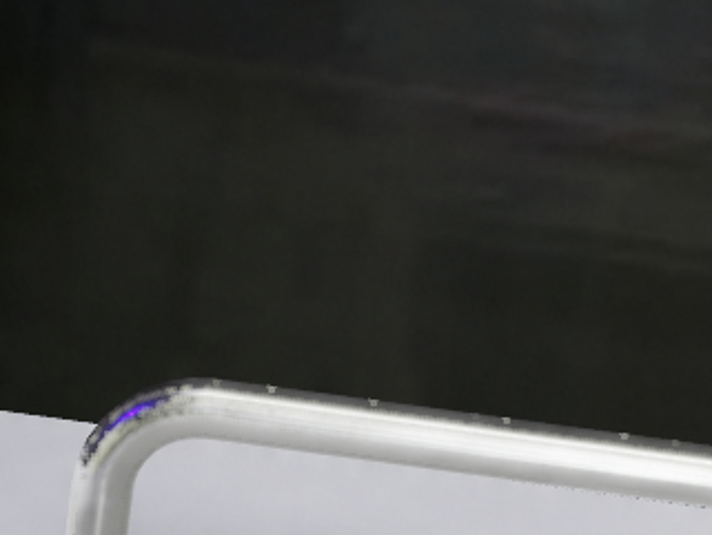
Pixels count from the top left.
the depth at point [373, 192]?
approximately 94.7 cm
Guess how far point [633, 9] is from the lens.
approximately 91.9 cm
How far away does point [265, 265] sit from the point where this was shot?
approximately 95.9 cm
Say how far point [591, 345] is from point [285, 189].
approximately 17.2 cm
How far is point [398, 473] from where the picture was taken?
approximately 28.4 cm
Distance of point [398, 473] relative to point [265, 265]?
approximately 67.7 cm
Tell me if point [591, 345] is beyond 50 cm from the camera. Yes or no?
yes
Let me check the distance from point [633, 9] to point [429, 218].
approximately 14.4 cm
